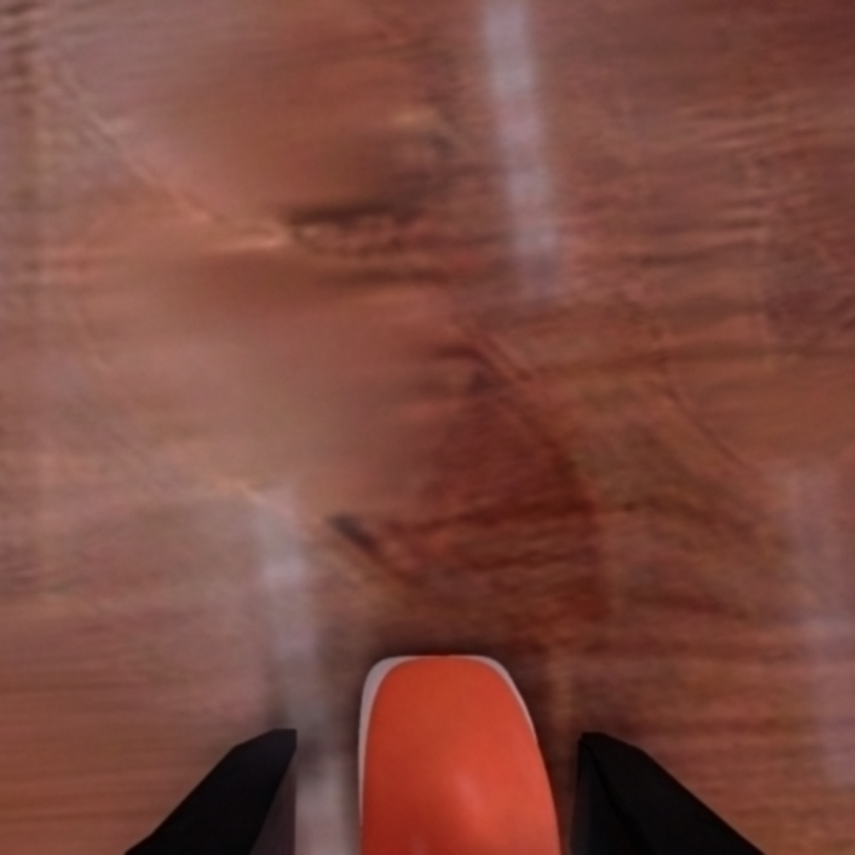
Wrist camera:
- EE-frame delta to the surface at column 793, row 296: 0.08 m to the right, 0.10 m up and 0.01 m forward
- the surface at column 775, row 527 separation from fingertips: 0.09 m
